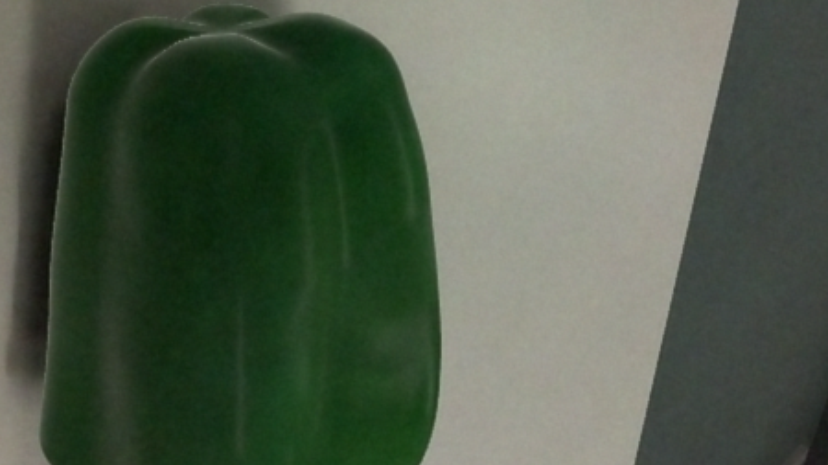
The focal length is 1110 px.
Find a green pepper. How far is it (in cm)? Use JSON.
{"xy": [293, 226], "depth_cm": 16.2}
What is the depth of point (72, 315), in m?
0.183
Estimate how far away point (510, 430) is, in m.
0.390
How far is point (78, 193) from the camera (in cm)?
17.6
